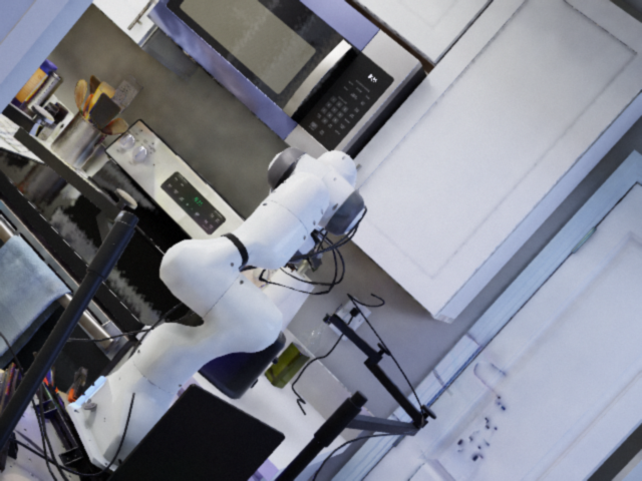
[INFO] spatial distance the surface at (x=247, y=207) to the surface at (x=60, y=217): 2.2 ft
[INFO] depth reading for the surface at (x=497, y=104): 7.2 ft
[INFO] depth to the surface at (x=332, y=416): 4.9 ft
[INFO] the surface at (x=60, y=217) depth (from camera): 7.4 ft
[INFO] depth at the surface at (x=152, y=4): 8.3 ft
[INFO] camera range to the surface at (x=303, y=455): 4.9 ft
[INFO] point-to-point distance the surface at (x=152, y=4)–the surface at (x=303, y=455): 5.2 ft
